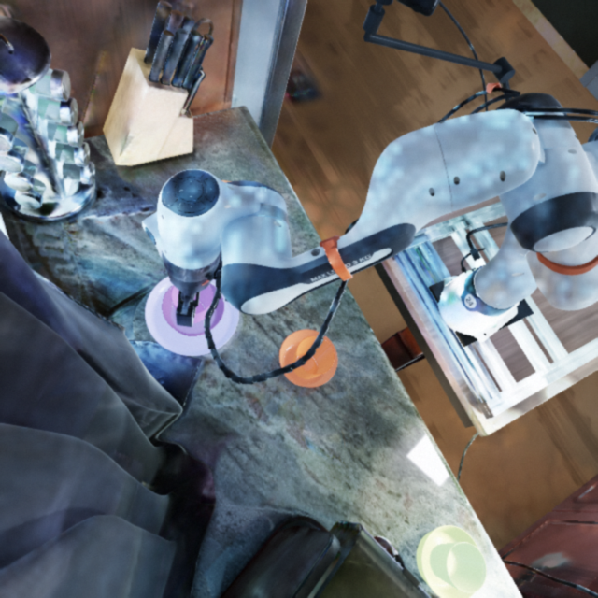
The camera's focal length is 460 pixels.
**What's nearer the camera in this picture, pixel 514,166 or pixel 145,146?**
Of pixel 514,166 and pixel 145,146, the lower depth value goes to pixel 514,166.

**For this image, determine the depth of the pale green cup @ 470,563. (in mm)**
Measured from the camera, the pale green cup @ 470,563 is 822 millimeters away.

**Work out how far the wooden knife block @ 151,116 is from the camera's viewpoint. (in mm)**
The z-distance from the camera to the wooden knife block @ 151,116 is 937 millimeters.

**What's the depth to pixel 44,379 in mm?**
The camera sees pixel 44,379 at a depth of 318 millimeters.

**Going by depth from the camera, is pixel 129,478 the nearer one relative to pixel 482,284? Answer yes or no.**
Yes.

